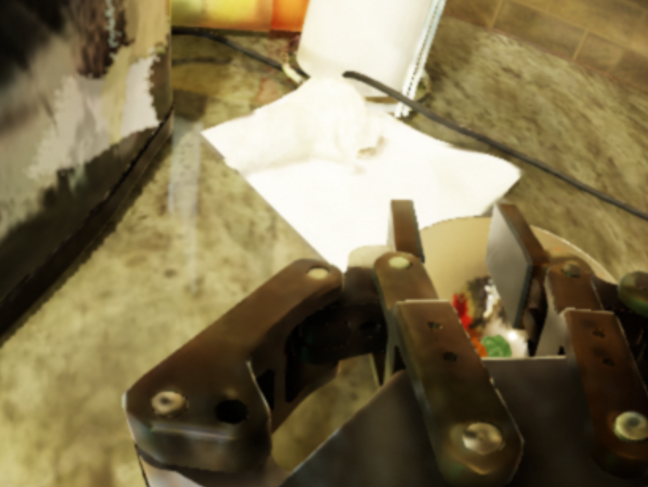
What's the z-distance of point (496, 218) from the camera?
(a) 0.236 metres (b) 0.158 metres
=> (b) 0.158 metres
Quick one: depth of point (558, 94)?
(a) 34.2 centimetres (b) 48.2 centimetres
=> (b) 48.2 centimetres
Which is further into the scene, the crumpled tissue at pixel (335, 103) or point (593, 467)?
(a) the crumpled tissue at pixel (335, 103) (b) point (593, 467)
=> (a) the crumpled tissue at pixel (335, 103)
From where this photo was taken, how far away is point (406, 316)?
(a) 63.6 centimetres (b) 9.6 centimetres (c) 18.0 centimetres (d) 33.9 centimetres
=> (b) 9.6 centimetres
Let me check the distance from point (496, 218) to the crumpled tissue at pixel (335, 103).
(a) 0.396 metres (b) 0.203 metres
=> (b) 0.203 metres
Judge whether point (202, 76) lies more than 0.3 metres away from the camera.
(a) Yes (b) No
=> (a) Yes
